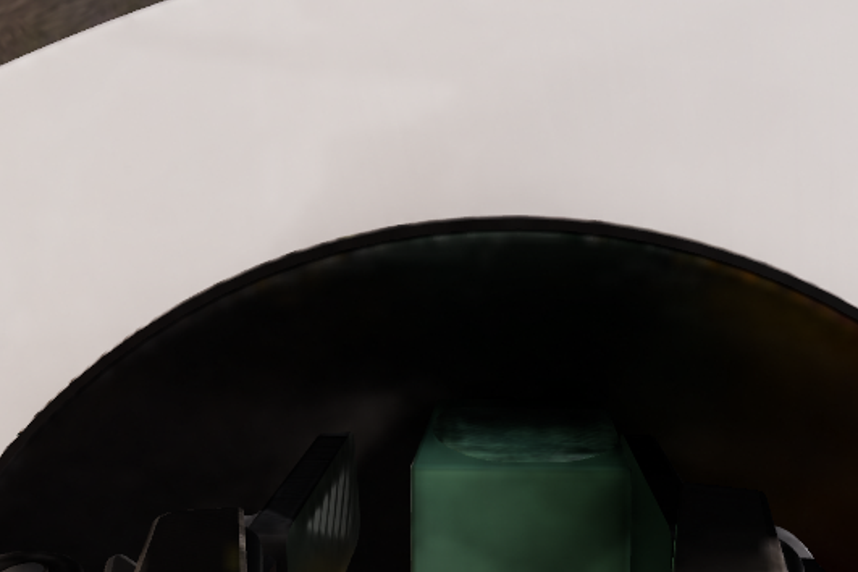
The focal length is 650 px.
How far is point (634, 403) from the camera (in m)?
0.14
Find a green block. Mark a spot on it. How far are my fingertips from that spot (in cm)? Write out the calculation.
Where the fingertips would meet: pixel (489, 476), depth: about 12.5 cm
Green block: pixel (543, 487), depth: about 10.8 cm
Forward = object depth - fingertip depth = 10.8 - 12.5 = -1.7 cm
Right of the fingertips: about 0.9 cm
Down from the fingertips: about -0.4 cm
Straight-line distance = sqrt(forward^2 + right^2 + down^2) = sqrt((-1.7)^2 + 0.9^2 + (-0.4)^2) = 2.0 cm
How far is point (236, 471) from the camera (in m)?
0.13
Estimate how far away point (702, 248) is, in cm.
7.9
